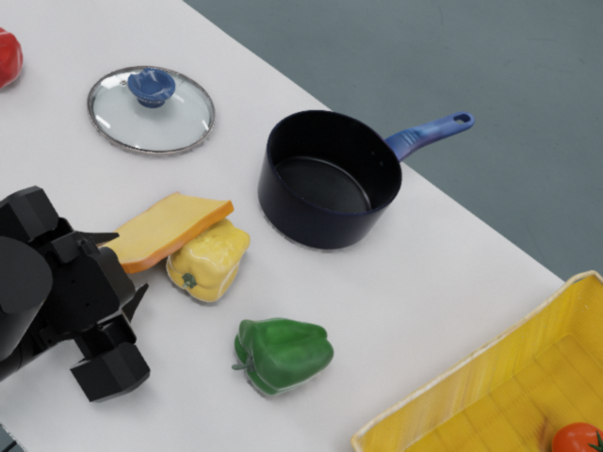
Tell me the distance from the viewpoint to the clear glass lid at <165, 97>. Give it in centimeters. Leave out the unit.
69.0
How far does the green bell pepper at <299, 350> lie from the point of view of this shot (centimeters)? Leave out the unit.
51.5
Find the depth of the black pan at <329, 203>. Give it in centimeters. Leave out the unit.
71.4
